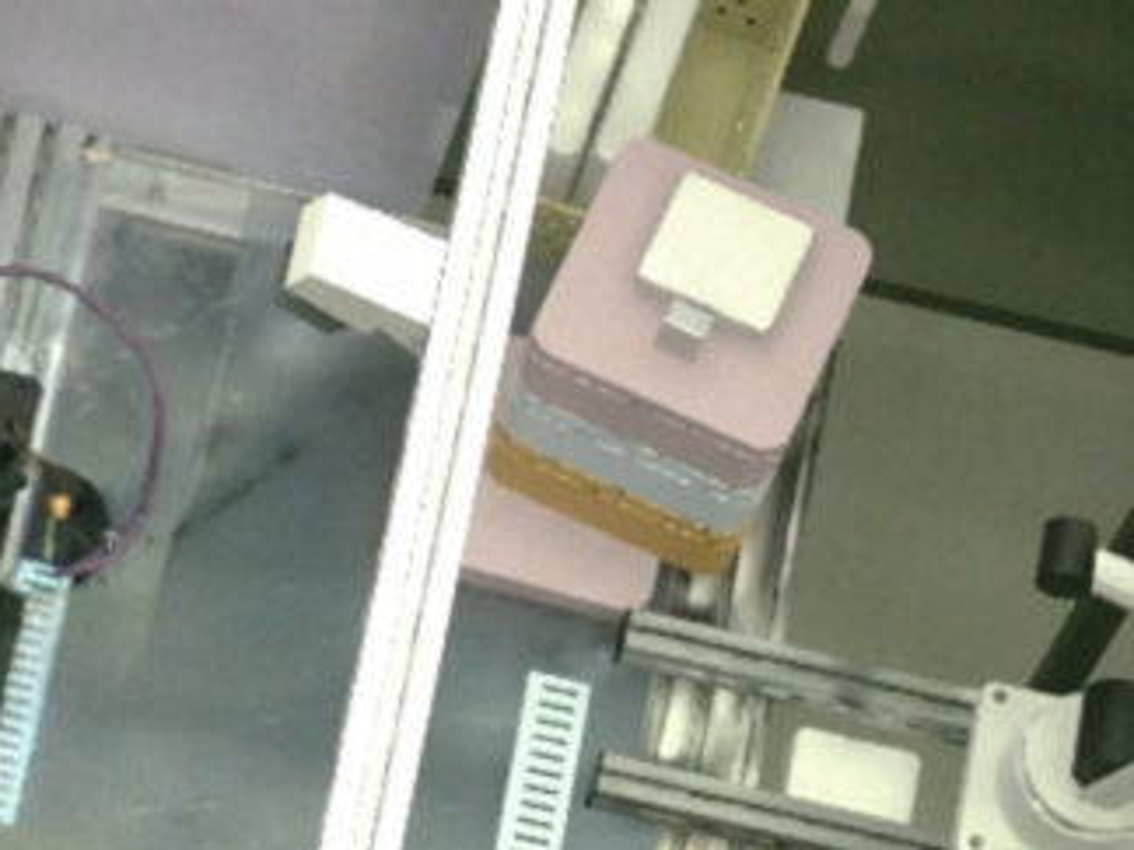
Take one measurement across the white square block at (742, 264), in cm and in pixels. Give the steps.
True span ~ 9.5 cm
Endpoints: (658, 226), (790, 286)
Span in the image = sqrt((790 - 658)**2 + (286 - 226)**2) = 145 px
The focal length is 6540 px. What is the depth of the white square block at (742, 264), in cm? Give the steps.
Depth = focal length * true span / span in the image = 6540 * 9.5 / 145 = 428.5 cm
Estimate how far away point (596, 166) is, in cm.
443.7
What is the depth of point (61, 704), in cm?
435.6
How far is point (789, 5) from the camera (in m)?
4.56
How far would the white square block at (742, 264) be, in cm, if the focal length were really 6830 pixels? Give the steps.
Depth = focal length * true span / span in the image = 6830 * 9.5 / 145 = 447.5 cm
